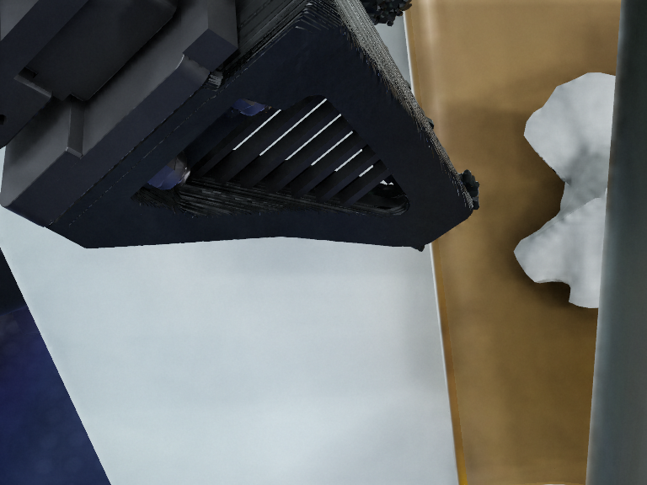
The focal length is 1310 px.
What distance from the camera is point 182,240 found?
0.240 meters

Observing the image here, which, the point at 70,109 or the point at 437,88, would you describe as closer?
the point at 70,109

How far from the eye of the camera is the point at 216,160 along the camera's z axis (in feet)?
0.778

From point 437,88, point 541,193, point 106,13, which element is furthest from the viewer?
point 437,88

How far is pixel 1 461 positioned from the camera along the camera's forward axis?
1.454 m

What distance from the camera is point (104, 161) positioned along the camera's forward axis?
215 millimetres

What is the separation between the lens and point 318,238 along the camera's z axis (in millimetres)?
256

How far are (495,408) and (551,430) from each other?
0.013 meters

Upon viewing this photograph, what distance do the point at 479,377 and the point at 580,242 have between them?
39mm

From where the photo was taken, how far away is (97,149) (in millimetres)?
213

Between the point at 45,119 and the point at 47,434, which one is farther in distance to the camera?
the point at 47,434

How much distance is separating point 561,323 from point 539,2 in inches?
4.74

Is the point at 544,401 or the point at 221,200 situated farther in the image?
the point at 544,401

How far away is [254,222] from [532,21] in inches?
6.61

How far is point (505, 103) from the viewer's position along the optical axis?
360 millimetres

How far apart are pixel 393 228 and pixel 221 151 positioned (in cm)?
4.2

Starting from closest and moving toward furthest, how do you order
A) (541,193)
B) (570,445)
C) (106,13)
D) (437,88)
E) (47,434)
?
(106,13) → (570,445) → (541,193) → (437,88) → (47,434)

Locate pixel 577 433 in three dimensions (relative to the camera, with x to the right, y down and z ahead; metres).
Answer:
(0.056, 0.042, 0.288)

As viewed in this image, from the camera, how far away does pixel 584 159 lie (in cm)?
32.3

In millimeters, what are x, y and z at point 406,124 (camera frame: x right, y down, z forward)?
(15, -21, 232)

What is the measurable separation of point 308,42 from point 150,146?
3.2 cm

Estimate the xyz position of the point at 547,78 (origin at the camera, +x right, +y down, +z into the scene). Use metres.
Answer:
(0.062, -0.046, 0.365)

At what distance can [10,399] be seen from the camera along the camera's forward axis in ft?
4.949
